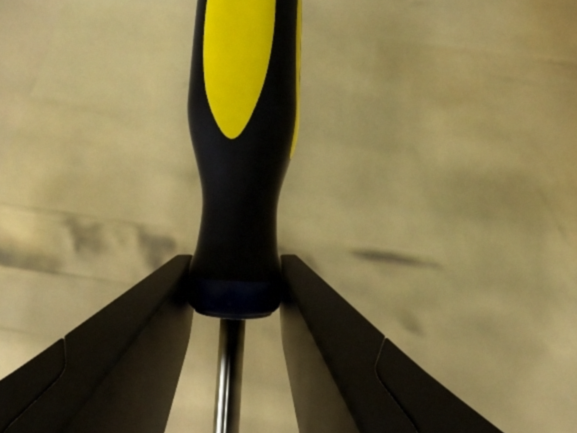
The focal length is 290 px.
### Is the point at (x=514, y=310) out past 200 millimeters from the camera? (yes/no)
No

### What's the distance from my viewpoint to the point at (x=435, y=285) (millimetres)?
118 millimeters

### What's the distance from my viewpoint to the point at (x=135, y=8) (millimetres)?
128 millimeters

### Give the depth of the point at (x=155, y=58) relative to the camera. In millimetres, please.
124 millimeters

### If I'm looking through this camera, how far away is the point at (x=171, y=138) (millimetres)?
118 millimeters

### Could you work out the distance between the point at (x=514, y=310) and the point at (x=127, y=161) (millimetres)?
161 millimeters

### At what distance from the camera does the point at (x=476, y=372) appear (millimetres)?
113 millimeters

